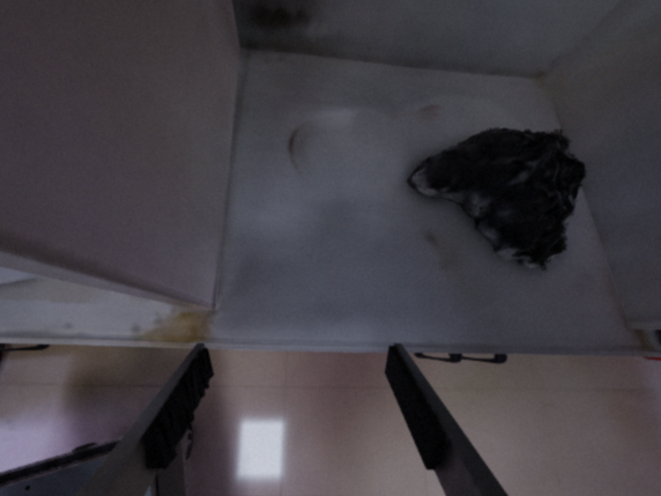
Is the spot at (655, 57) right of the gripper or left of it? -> right
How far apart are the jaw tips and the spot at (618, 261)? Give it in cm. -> roughly 28.2 cm
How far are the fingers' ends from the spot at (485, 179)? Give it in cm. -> roughly 19.3 cm
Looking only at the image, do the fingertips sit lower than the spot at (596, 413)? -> no
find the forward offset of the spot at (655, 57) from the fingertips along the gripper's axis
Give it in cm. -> roughly 12.5 cm
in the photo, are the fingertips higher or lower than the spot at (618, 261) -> lower
